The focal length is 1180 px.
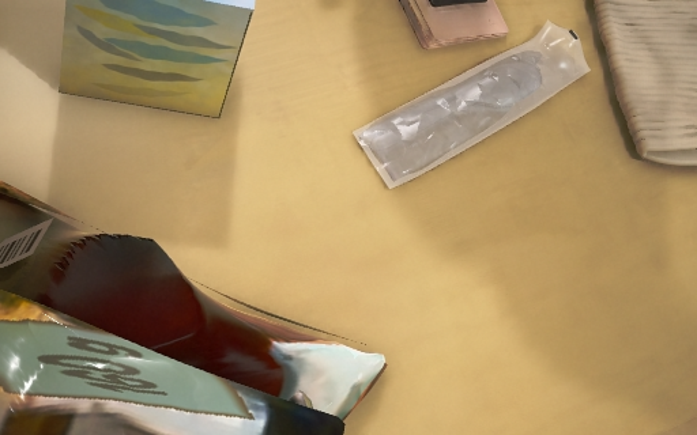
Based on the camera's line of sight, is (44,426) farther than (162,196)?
No

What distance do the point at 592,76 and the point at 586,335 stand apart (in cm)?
21.9

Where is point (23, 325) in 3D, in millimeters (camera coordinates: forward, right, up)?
(615, -169, -56)

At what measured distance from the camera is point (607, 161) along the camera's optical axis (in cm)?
88.6

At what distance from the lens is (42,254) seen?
67.8cm

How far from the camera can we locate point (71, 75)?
30.15 inches

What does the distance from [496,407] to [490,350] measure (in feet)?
0.13

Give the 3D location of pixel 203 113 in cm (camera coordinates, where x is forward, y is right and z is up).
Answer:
(80.4, -9.9, 7.1)

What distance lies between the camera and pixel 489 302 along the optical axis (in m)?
0.80

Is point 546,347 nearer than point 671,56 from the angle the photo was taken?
Yes

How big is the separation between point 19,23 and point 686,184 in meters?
0.50

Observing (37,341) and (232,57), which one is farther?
(232,57)

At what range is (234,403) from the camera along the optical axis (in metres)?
0.62

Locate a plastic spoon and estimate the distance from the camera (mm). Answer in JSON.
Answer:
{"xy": [422, 139], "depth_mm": 834}

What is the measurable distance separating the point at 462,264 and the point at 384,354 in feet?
0.30

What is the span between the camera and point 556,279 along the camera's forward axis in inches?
32.56

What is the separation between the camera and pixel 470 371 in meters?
0.78

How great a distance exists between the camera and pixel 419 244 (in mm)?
809
